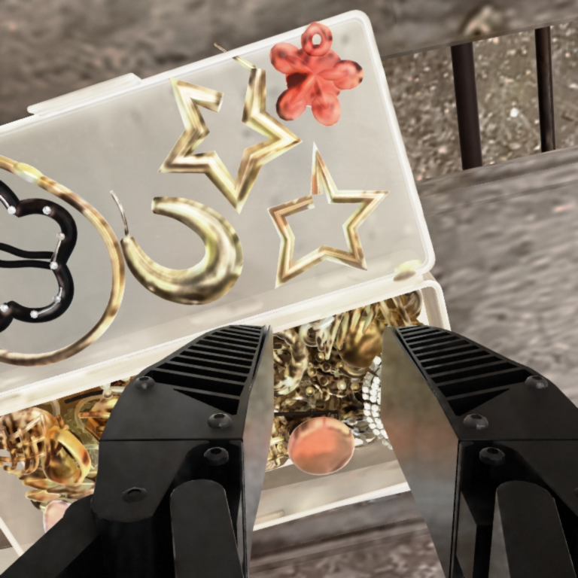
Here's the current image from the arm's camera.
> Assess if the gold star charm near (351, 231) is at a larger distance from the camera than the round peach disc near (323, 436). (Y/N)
N
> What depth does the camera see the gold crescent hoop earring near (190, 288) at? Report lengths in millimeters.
178 mm
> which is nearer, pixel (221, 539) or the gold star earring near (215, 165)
pixel (221, 539)
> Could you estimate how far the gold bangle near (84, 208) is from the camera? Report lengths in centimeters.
17.6 cm
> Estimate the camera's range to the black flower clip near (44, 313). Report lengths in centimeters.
18.1 cm
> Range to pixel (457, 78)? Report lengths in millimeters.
411 mm
